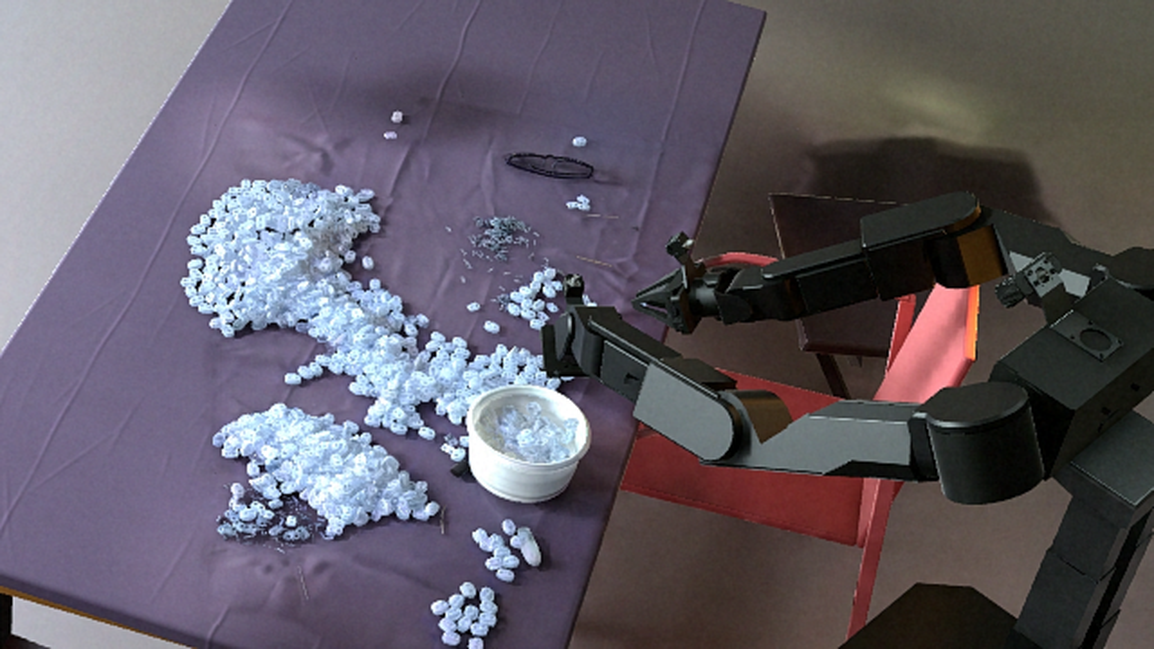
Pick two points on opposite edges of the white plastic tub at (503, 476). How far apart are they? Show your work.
True size ≈ 16.2 cm
Edge pixels: (468, 443), (589, 443)
Apparent size = 589 − 468 = 121 px
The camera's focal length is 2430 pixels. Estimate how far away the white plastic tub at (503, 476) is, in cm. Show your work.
Depth = focal length × true size ÷ apparent size = 2430 × 16.2 ÷ 121 = 325.3 cm
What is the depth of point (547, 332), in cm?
336.6
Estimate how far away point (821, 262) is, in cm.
339.9
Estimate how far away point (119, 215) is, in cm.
357.2
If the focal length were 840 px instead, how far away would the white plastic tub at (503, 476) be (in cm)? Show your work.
Depth = focal length × true size ÷ apparent size = 840 × 16.2 ÷ 121 = 112.5 cm
